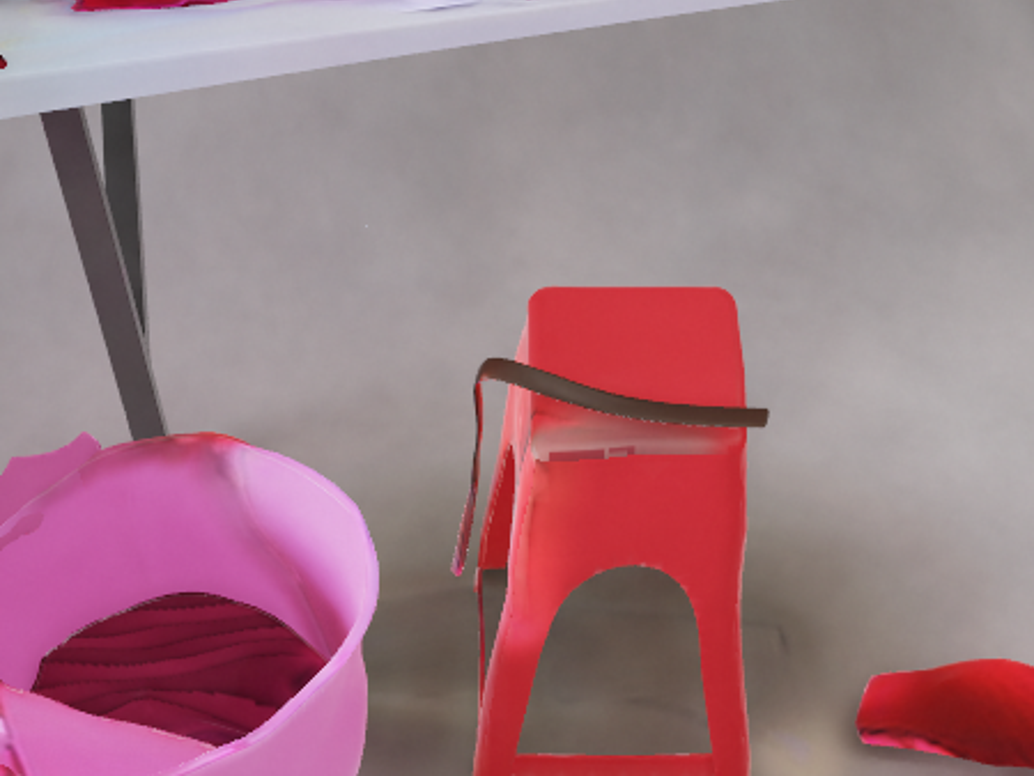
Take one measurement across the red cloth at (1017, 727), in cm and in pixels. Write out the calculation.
Real span ≈ 11.5 cm
Edge pixels: (1013, 766), (1025, 664)
Span in the image = √((1025 - 1013)² + (766 - 664)²) = 103 px
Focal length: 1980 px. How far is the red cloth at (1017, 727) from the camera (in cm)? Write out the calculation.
Distance from the camera = focal length · real span / span in the image = 1980 · 11.5 / 103 = 221.1 cm
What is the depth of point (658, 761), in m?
2.072
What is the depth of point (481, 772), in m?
2.125
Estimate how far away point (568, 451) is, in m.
1.788
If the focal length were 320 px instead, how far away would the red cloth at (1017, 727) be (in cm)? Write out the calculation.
Distance from the camera = focal length · real span / span in the image = 320 · 11.5 / 103 = 35.7 cm
